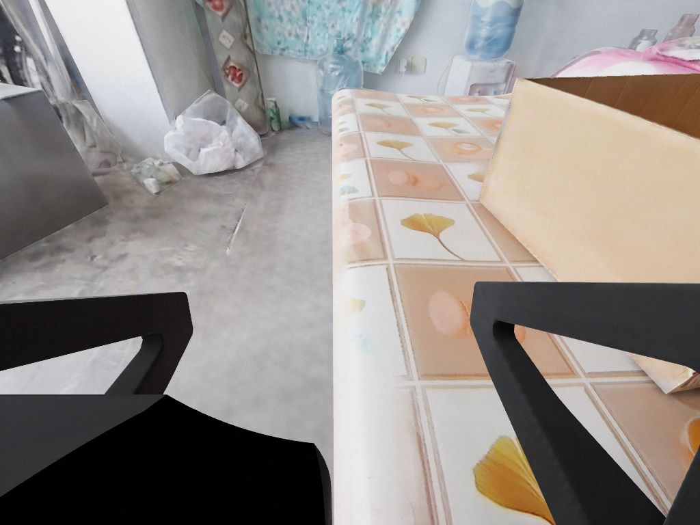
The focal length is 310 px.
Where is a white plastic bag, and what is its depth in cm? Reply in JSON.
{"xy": [218, 130], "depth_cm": 136.7}
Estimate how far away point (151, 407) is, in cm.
1.5
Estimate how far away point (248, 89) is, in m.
1.654
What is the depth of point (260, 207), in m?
1.253
